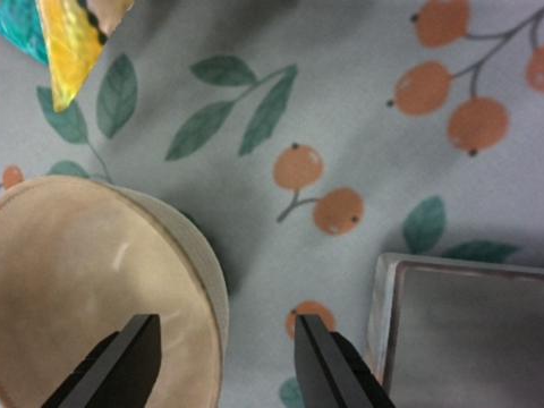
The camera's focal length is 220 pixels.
Which is the more faraway one, the spot at (440, 290) or the spot at (363, 349)?

The farther one is the spot at (363, 349).

What's the distance from my viewpoint to the spot at (365, 180)?

4.4 in from the camera.

Estimate the extra distance from the camera to the spot at (93, 69) compared with the spot at (519, 357).

The spot at (93, 69) is 0.9 in farther back.

What is the depth value of the spot at (59, 137)?

Approximately 5.0 in.

Report the depth value at the spot at (134, 15).

It's roughly 4.5 in from the lens.

How far does the spot at (365, 180) sit from the spot at (59, 137)?

7.3 in or so.

